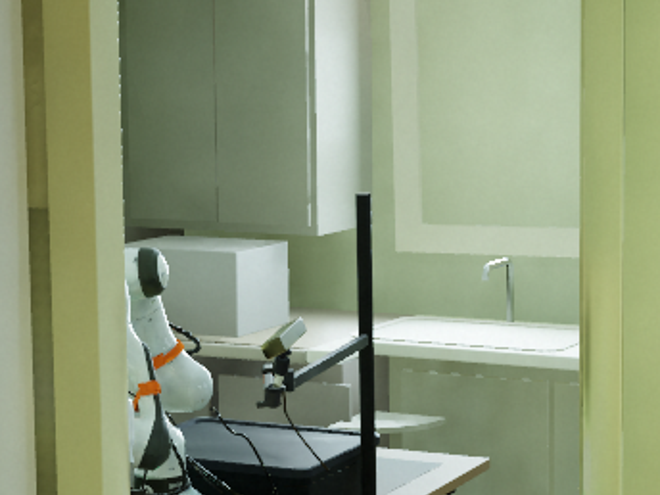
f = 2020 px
does the camera sit more than 2.2 m from point 346,467
Write 1 for yes and 0 for no. Answer: 1
When you look at this picture and think about how far things are from the camera, which would you say is nearer, point 643,41 or point 93,236? Answer in a sentence. Answer: Of point 643,41 and point 93,236, the camera is closer to point 643,41.
What's the distance from my viewpoint to point 371,357 (metres)? Answer in a sentence. Answer: Point 371,357 is at a depth of 4.57 m.
Does point 367,252 appear closer to the camera than point 83,288 in this picture? Write 1 for yes and 0 for no. Answer: 0
What's the range from the camera to point 144,438 (metres)? Answer in a sentence. Answer: Point 144,438 sits 3.86 m from the camera.
